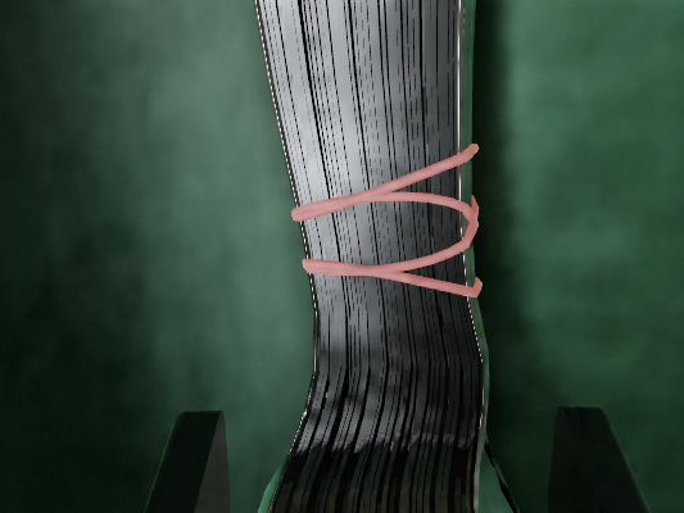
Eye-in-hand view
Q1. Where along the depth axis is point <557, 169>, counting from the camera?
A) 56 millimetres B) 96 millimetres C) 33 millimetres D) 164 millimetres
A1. D) 164 millimetres

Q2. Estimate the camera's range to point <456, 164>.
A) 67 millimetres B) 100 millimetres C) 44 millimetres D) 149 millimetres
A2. D) 149 millimetres

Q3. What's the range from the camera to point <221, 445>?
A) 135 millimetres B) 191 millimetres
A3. A) 135 millimetres

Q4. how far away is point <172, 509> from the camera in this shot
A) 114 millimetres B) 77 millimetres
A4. A) 114 millimetres

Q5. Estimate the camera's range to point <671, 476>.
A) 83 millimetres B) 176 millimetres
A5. B) 176 millimetres

